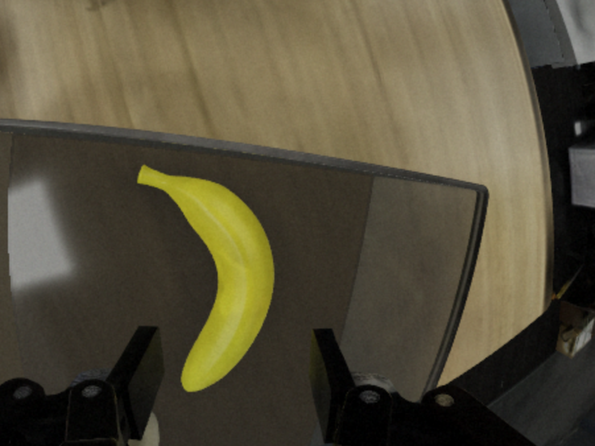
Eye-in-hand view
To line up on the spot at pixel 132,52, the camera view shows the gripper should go up.
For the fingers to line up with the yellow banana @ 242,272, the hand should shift 1 mm right.
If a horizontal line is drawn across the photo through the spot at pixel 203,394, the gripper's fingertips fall above it.
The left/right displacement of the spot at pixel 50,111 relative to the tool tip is 136 mm left.
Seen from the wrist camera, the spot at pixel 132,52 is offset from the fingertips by 76 mm left.
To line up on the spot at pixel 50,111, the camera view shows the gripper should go up.
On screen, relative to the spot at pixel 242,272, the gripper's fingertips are lower.
